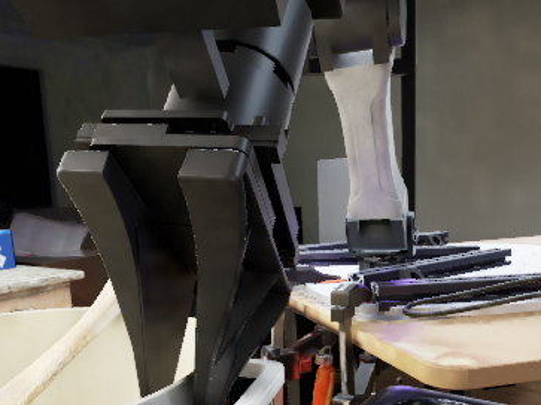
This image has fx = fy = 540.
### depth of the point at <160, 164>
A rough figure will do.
Approximately 20 centimetres.

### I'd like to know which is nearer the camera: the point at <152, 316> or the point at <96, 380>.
The point at <152, 316>.

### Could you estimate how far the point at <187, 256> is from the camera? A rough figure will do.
Approximately 25 centimetres.

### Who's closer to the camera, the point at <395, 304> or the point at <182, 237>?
The point at <182, 237>.

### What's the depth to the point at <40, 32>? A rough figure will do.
Approximately 20 centimetres.

